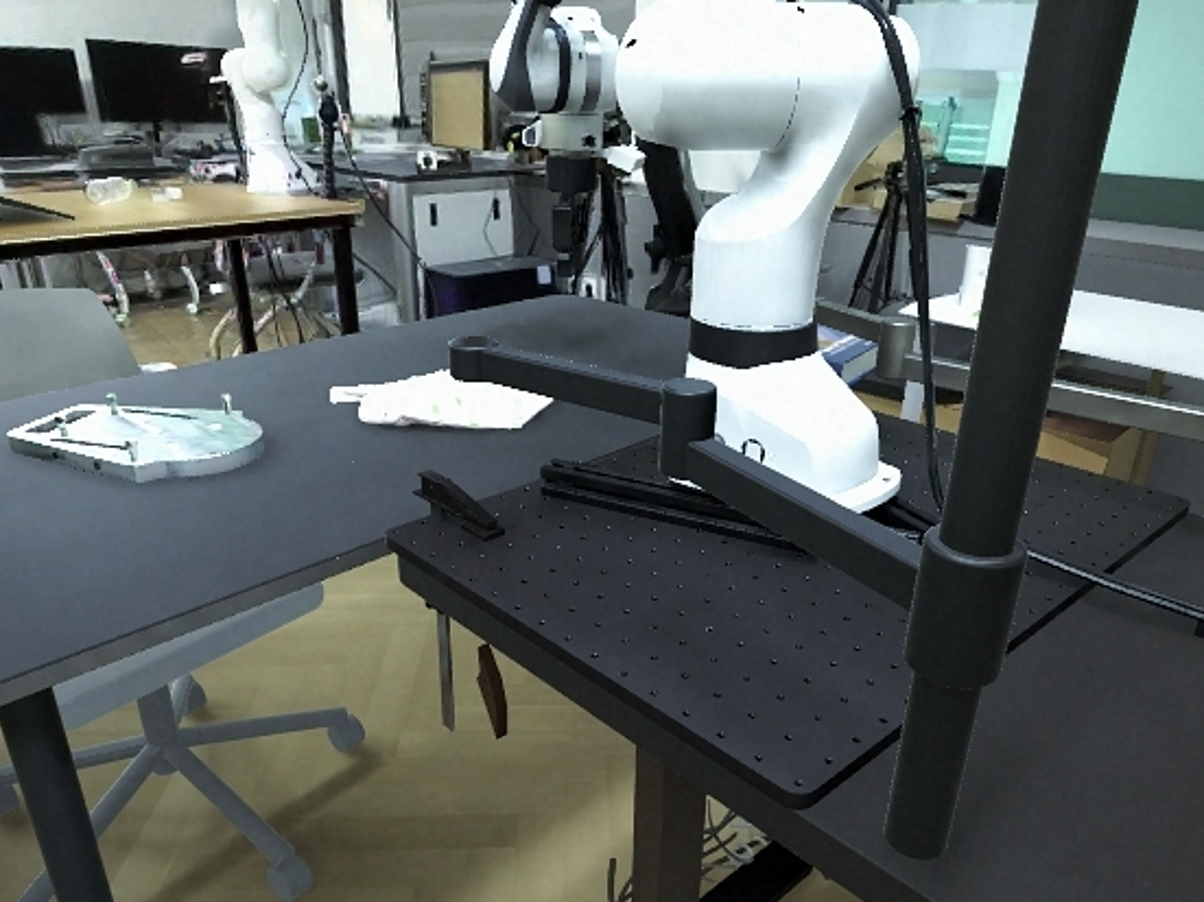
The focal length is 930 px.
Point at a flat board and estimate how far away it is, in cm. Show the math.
Position in the image: (228, 433)
Opposite edges: (8, 438), (264, 438)
Size in the image = 264 - 8 = 256 px
Real size ≈ 28.1 cm
Distance from the camera = focal length * real size / size in the image = 930 * 28.1 / 256 = 102.1 cm
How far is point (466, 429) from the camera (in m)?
1.155
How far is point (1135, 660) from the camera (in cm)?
69.6
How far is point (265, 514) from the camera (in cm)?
92.0
